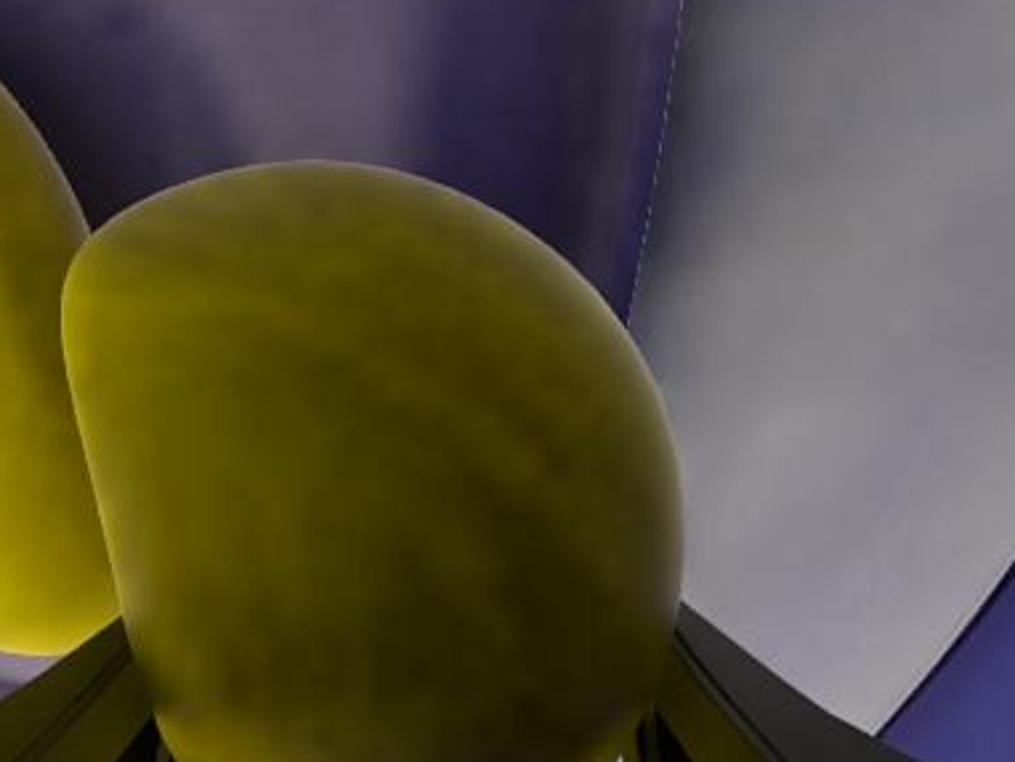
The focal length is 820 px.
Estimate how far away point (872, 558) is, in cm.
17.6
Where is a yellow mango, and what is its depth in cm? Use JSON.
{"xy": [405, 404], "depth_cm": 5.2}
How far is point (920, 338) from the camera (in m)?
0.14
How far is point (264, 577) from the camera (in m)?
0.06
